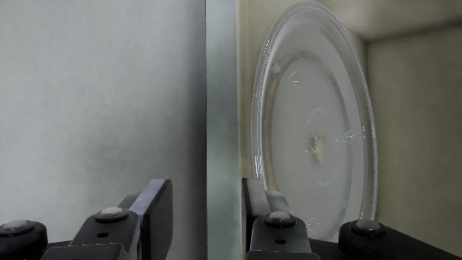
What left/right and up/down correction puts pixel x=36, y=214 dead ahead of the jaws in centimetres? Round it.

9 cm to the left / 2 cm down

From the wrist camera view, how far is pixel x=189, y=84 from the fingertips in centimetres? Round it.

17 cm

What move do the gripper fingers need, in their own frame, to reach pixel x=428, y=37 in centimetres? Round it.

24 cm to the right / 8 cm up / 34 cm forward

